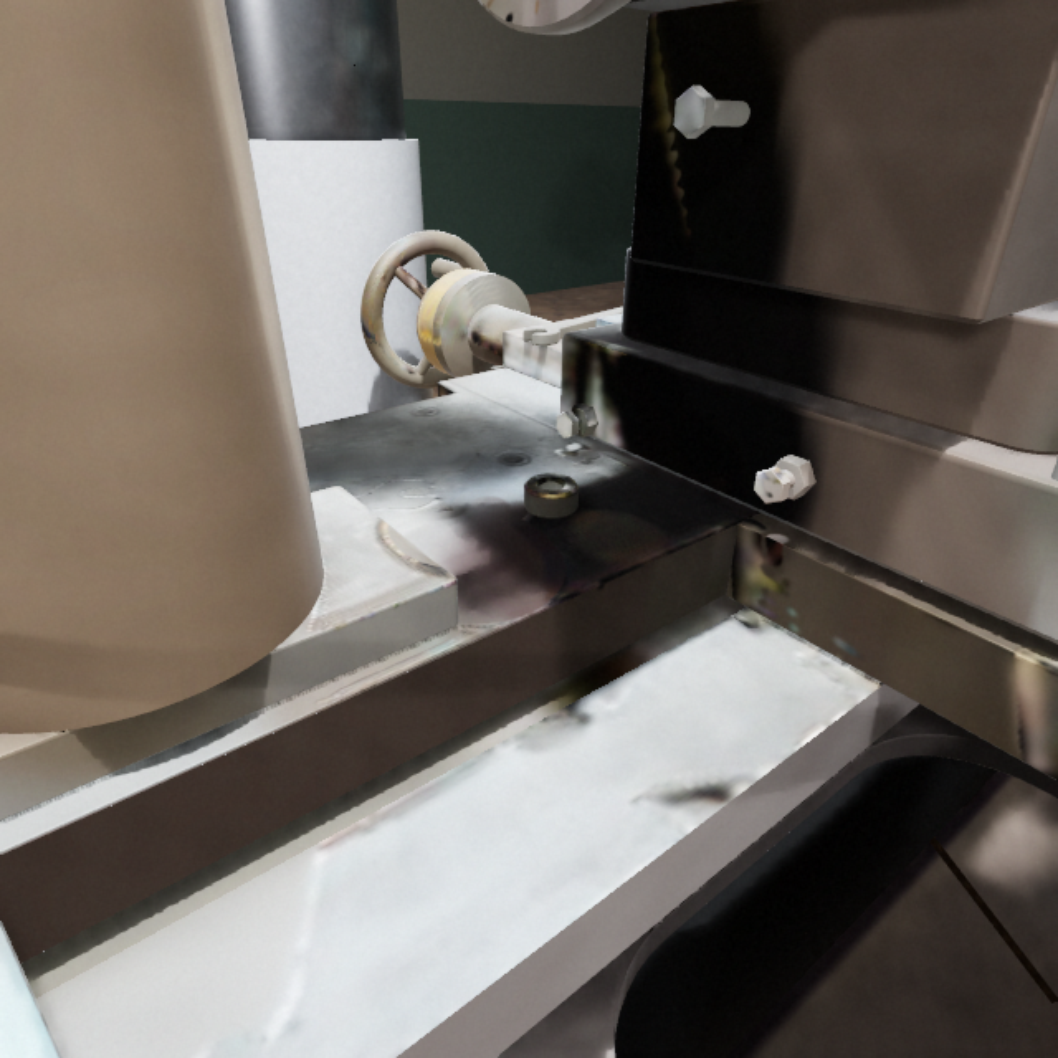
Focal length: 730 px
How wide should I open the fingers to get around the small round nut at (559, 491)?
Approx. 1.8 centimetres.
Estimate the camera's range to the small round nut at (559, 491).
Approx. 24.5 centimetres.
